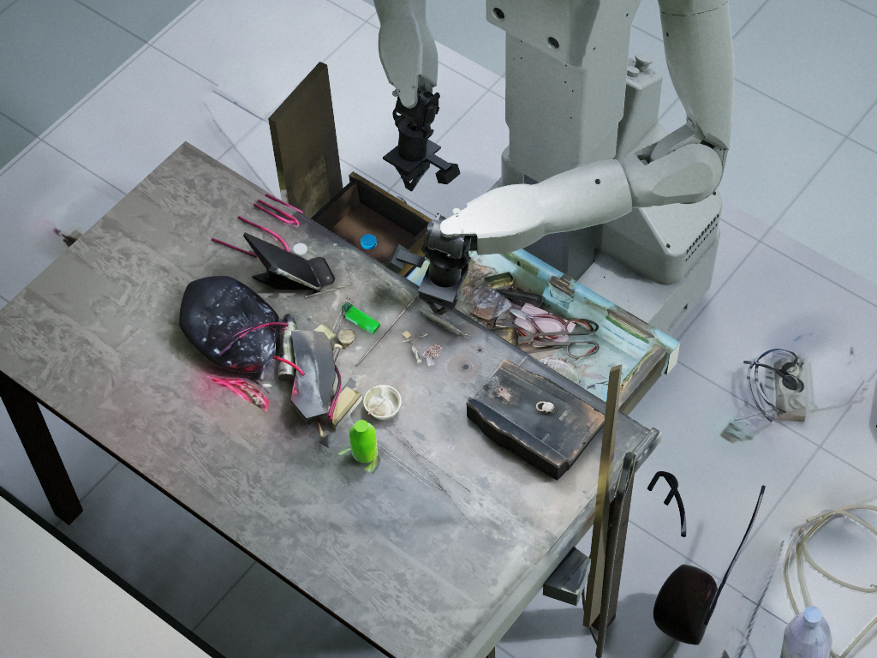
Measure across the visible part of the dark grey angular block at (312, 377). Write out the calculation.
Actual size ≈ 7.3 cm
Edges: (294, 377), (335, 377)
Size in the image = 335 − 294 = 41 px
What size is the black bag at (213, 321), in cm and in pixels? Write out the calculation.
Actual size ≈ 18.0 cm
Edges: (179, 317), (275, 329)
Size in the image = √((275 − 179)² + (329 − 317)²) = 97 px
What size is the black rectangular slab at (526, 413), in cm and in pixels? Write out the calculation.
Actual size ≈ 22.4 cm
Edges: (483, 386), (584, 450)
Size in the image = √((584 − 483)² + (450 − 386)²) = 120 px
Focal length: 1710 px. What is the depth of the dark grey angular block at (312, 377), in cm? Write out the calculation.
Depth = focal length × actual size / size in the image = 1710 × 7.3 / 41 = 304.5 cm
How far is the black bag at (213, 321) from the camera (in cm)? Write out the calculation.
Depth = focal length × actual size / size in the image = 1710 × 18.0 / 97 = 317.3 cm
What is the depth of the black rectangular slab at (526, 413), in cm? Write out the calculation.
Depth = focal length × actual size / size in the image = 1710 × 22.4 / 120 = 319.2 cm
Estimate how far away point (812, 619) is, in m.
3.220
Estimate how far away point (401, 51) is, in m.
3.239
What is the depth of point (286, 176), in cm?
345.6
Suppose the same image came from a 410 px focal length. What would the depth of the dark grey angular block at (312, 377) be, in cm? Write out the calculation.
Depth = focal length × actual size / size in the image = 410 × 7.3 / 41 = 73.0 cm
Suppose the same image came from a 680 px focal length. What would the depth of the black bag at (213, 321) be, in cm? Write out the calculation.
Depth = focal length × actual size / size in the image = 680 × 18.0 / 97 = 126.2 cm
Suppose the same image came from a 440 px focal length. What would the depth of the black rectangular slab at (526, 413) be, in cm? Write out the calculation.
Depth = focal length × actual size / size in the image = 440 × 22.4 / 120 = 82.1 cm
